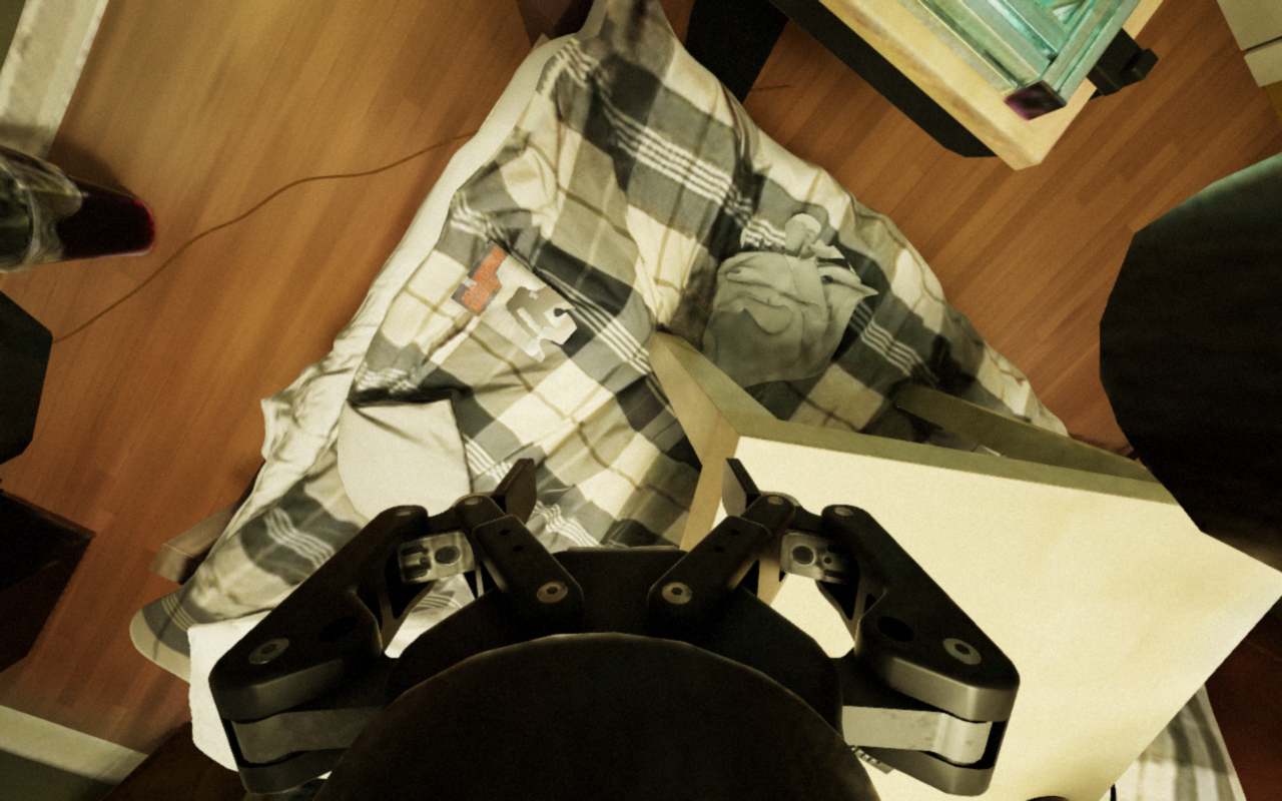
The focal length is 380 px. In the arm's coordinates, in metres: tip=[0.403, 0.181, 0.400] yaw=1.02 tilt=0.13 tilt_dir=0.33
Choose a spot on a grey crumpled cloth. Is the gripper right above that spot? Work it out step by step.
Grey crumpled cloth: at (774, 306)
Going straight down, the gripper lands at: (609, 327)
Offset right in the picture ≈ 0.218 m
Offset up in the picture ≈ 0.041 m
Picture right, in the arm's axes = (cos(yaw), sin(yaw)) = (cos(1.02), sin(1.02)) = (0.523, 0.852)
Picture up, in the arm's axes = (-sin(yaw), cos(yaw)) = (-0.852, 0.523)
Move = offset right × picture right + offset up × picture up = 0.218 × (0.523, 0.852) + 0.041 × (-0.852, 0.523) = (0.079, 0.207) m
New position = tip + move = (0.403, 0.181) + (0.079, 0.207) = (0.482, 0.388) m
Distance to move = √(0.079² + 0.207²) = 0.222 m
Lined up (within 0.02 m)? 0.222 ≥ 0.02, so no
